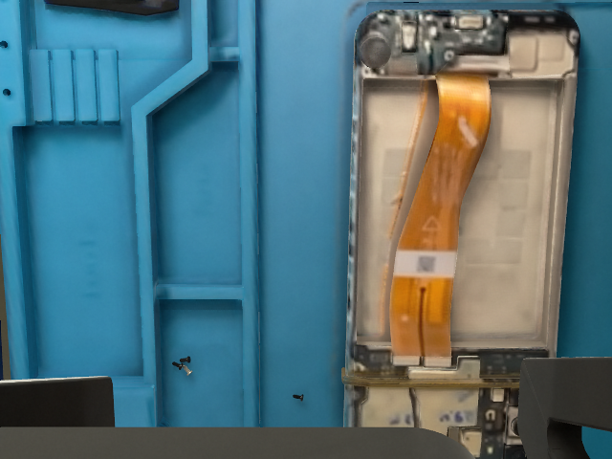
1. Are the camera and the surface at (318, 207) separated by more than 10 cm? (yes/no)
yes
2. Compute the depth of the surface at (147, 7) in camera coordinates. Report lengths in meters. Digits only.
0.219
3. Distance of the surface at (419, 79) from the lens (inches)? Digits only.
8.8
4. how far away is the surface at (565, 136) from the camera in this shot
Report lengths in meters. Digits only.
0.219
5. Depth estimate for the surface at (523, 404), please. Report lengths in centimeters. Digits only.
12.1
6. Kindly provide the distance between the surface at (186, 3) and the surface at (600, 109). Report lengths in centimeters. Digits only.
14.4
